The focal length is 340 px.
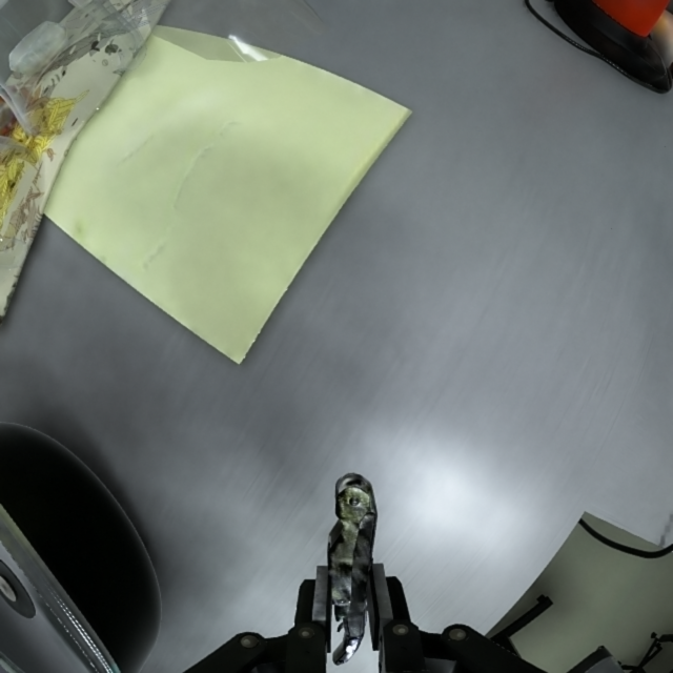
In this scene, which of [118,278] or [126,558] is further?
[118,278]

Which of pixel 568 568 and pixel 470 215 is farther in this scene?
pixel 568 568

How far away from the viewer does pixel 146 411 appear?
20.7cm

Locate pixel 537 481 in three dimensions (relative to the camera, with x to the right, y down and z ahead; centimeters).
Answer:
(14.6, 10.5, 20.5)

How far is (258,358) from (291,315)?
0.109 ft

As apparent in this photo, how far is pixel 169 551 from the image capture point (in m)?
0.206

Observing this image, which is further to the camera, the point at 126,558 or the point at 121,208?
the point at 121,208

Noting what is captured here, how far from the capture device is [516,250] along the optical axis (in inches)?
8.14

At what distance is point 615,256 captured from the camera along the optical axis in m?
0.206

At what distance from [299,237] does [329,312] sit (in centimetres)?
5.0

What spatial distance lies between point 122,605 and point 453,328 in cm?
27.3

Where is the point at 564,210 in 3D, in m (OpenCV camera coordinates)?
(0.170, -0.094, 0.207)

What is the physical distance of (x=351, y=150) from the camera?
205mm

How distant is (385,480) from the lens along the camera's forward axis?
0.676 ft

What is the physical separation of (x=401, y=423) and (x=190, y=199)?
201 millimetres

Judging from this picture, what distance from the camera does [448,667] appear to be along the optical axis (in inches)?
2.77

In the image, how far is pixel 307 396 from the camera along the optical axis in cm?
20.7
